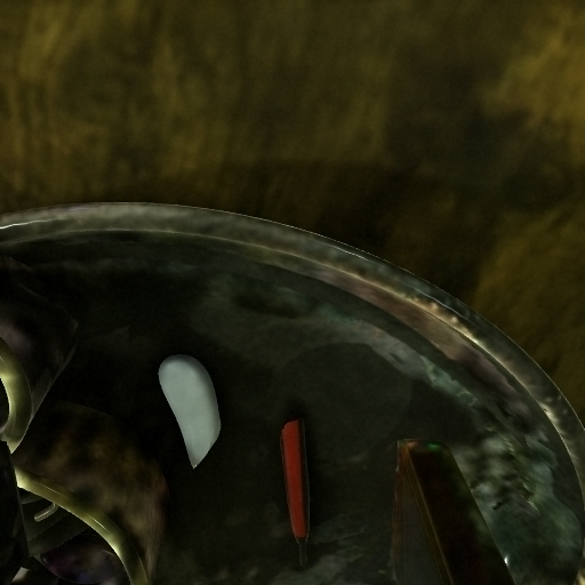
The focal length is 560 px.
Q: How much larger is the depth of pixel (22, 584) than that of pixel (237, 237)?
A: ~11.1 cm
Q: Pixel (581, 42) closer than 7 cm to the lens?
A: no
Q: Do you think pixel (233, 511) or pixel (106, 117) is closer to the camera?
A: pixel (106, 117)
Q: Pixel (574, 393) closer than 10 cm to the lens?
A: no
Q: How much distance separates the camera from pixel (18, 70)?
A: ~15.3 cm
